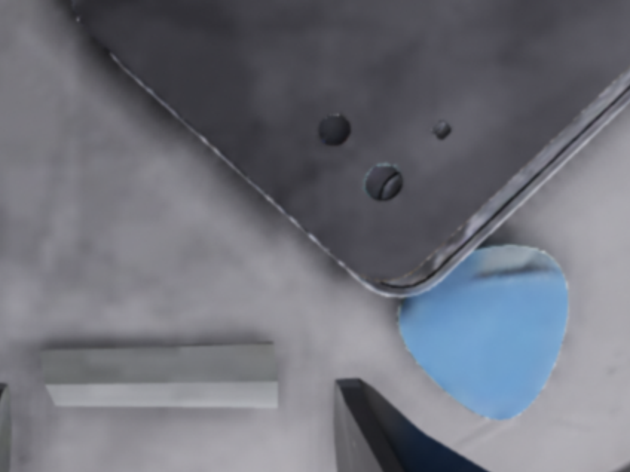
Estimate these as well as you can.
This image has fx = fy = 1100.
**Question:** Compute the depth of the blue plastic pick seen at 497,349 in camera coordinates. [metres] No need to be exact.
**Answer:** 0.20m.

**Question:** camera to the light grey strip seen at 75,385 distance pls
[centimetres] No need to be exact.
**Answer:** 20cm.

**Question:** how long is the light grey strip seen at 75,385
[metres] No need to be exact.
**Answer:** 0.04m.

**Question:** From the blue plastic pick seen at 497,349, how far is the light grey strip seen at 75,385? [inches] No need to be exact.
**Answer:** 3in.

